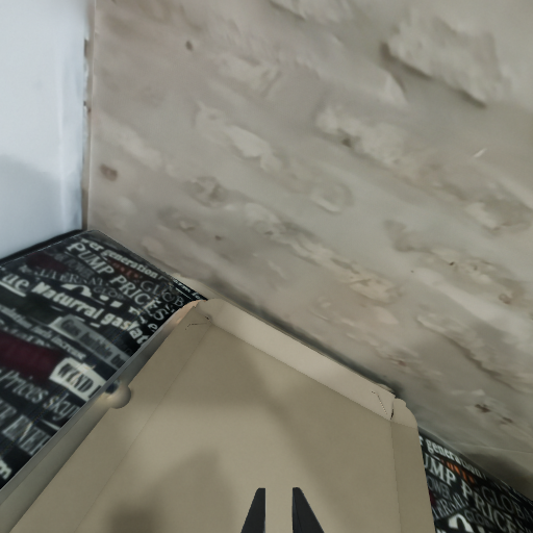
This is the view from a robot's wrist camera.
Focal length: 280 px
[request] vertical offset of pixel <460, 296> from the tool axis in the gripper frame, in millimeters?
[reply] up: 17
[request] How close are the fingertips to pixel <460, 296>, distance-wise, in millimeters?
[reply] 387
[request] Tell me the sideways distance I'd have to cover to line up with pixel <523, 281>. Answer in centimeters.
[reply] right: 31.9
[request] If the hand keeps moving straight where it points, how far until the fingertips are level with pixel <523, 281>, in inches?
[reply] 9.8
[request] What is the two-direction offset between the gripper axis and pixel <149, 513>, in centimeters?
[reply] left: 11.7, down: 16.2
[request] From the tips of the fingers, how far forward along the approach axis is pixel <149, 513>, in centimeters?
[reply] 13.7
